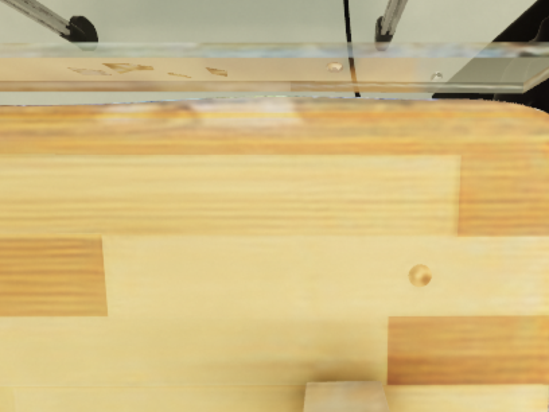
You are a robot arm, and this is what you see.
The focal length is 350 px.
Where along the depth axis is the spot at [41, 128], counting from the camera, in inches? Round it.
It's about 6 in away.
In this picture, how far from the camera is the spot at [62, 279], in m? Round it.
It's about 0.14 m away.
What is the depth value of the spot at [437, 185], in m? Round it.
Its depth is about 0.12 m.
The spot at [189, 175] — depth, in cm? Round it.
Maybe 13 cm.
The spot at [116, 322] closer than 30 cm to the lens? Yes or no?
yes
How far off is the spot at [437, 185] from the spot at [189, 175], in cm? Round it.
Estimated: 9 cm.
